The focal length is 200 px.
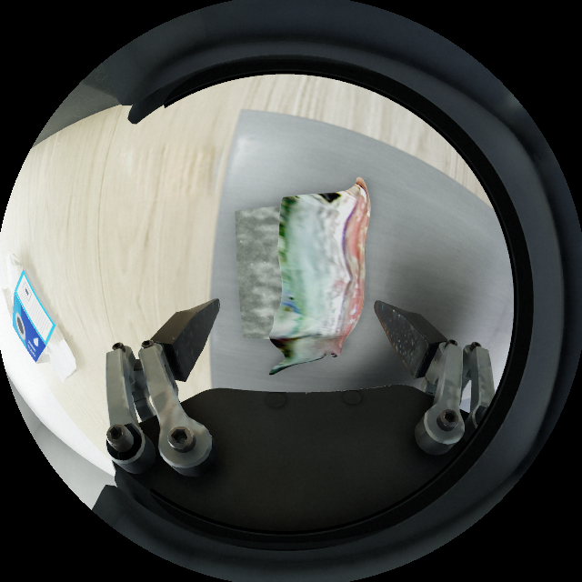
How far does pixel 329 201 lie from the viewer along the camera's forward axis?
0.13 metres

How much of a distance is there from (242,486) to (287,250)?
0.13 metres

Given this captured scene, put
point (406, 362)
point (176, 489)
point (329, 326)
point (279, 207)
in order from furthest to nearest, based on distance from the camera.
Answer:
point (329, 326) → point (279, 207) → point (406, 362) → point (176, 489)

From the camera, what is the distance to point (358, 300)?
15.6cm

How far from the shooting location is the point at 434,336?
0.236 ft

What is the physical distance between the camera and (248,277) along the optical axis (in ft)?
0.48

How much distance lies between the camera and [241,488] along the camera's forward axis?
0.076ft

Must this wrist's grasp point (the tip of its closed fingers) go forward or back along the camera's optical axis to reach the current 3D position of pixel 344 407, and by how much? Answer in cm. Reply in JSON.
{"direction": "back", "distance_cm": 9.4}

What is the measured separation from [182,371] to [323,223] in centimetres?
12.0

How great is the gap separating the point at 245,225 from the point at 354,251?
7.9 centimetres

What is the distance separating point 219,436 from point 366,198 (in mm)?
152

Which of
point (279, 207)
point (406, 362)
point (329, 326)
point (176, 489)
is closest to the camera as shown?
point (176, 489)

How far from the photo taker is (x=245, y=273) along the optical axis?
0.15 m

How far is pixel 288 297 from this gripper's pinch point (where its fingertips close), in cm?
1.0

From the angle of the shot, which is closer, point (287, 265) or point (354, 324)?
point (287, 265)

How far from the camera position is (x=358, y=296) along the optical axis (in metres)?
0.15

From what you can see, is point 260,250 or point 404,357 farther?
point 260,250

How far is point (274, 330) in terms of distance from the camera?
15.8 centimetres

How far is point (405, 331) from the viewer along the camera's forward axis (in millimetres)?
88

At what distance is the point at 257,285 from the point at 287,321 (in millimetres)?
35

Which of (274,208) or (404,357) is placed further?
(274,208)

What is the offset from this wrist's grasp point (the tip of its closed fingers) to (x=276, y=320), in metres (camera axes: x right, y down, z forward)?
(-0.015, 0.018, 0.015)

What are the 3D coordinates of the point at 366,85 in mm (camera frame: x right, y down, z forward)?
(6, -15, 9)

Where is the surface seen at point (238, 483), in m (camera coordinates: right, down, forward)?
(-0.009, 0.035, 0.024)

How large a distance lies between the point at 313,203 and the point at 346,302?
0.08m

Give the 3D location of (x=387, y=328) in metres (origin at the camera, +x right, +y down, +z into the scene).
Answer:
(0.056, 0.022, 0.107)

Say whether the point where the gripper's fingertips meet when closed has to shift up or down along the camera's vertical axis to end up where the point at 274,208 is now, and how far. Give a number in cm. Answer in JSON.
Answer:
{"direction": "up", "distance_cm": 5.8}
